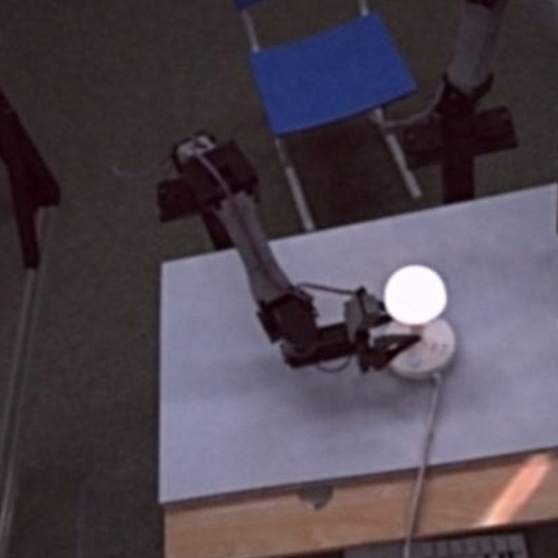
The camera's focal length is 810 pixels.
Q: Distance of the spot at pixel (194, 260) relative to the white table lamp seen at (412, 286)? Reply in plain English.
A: A straight line from the white table lamp seen at (412, 286) to the spot at pixel (194, 260) would be 52 cm long.
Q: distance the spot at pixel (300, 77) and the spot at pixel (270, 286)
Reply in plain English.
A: From the spot at pixel (300, 77) to the spot at pixel (270, 286) it is 110 cm.
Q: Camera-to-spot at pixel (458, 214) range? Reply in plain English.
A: In camera coordinates, the spot at pixel (458, 214) has a depth of 151 cm.
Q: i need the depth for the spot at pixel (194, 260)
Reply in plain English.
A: The camera is separated from the spot at pixel (194, 260) by 157 cm.
